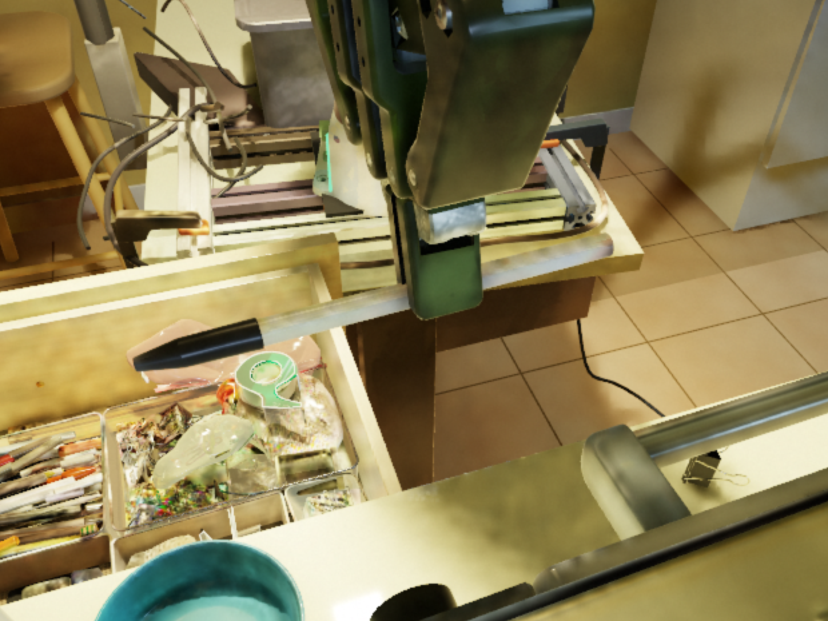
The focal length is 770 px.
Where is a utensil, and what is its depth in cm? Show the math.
Position in the image: (238, 339)
Edge pixels: (133, 363), (407, 297)
Apparent span = sqrt((407 - 133)^2 + (363 - 297)^2) = 282 px
Physical span ≈ 7.6 cm
Depth = focal length * physical span / apparent span = 770 * 7.6 / 282 = 20.8 cm
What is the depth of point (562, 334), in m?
2.000
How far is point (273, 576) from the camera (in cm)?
46.0
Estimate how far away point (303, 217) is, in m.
0.951
